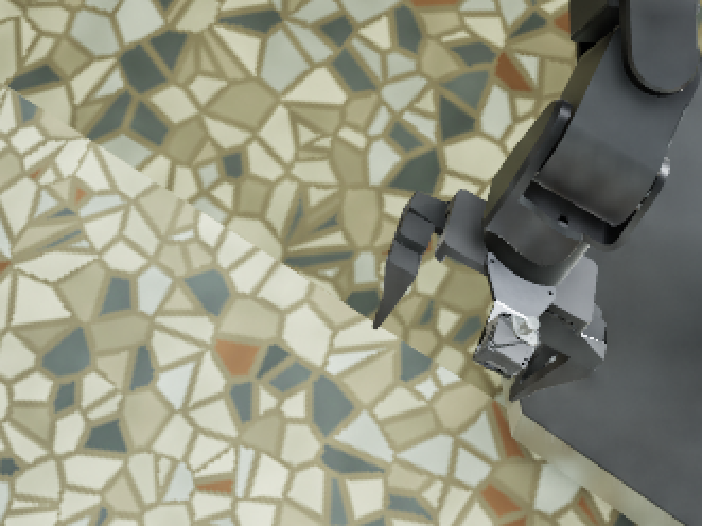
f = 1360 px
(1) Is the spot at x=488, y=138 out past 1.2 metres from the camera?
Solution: Yes.
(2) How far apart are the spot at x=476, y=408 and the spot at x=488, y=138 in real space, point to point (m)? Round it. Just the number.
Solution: 0.4
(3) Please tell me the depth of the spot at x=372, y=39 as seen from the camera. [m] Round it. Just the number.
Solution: 1.9
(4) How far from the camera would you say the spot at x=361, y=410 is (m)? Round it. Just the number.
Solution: 1.8
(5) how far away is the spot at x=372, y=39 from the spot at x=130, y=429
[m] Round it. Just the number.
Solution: 0.6
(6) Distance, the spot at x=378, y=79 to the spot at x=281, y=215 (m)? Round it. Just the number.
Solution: 0.2
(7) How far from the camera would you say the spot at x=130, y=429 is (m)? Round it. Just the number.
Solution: 1.8
